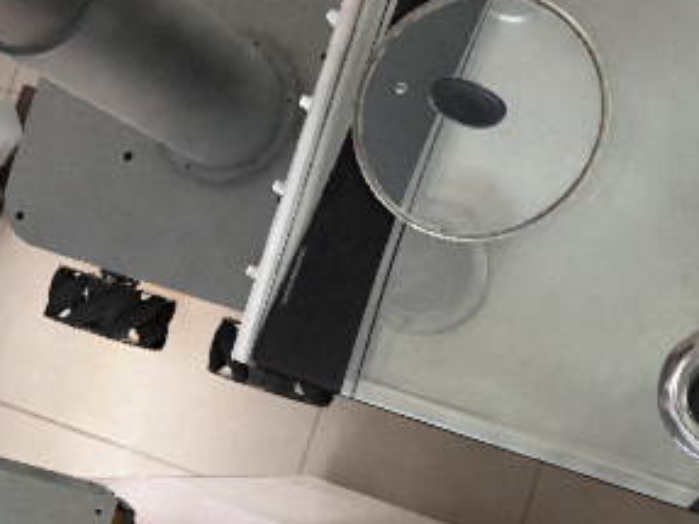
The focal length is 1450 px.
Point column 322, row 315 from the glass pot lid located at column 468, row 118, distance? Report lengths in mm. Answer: 200
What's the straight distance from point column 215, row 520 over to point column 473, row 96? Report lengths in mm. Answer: 444
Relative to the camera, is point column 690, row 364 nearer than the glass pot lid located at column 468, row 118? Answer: yes
